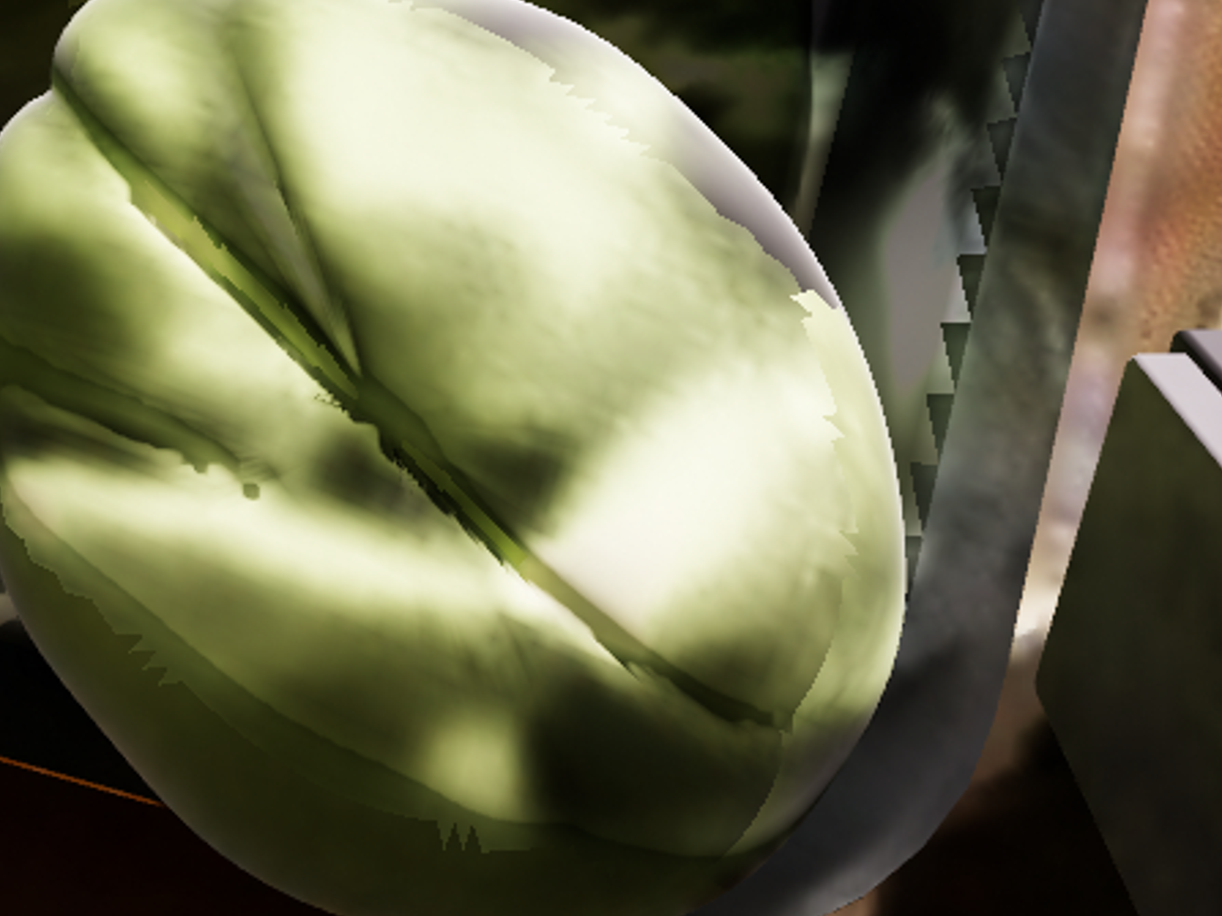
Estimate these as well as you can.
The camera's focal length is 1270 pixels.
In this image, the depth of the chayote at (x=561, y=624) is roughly 0.066 m.
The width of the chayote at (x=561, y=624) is 0.061 m.
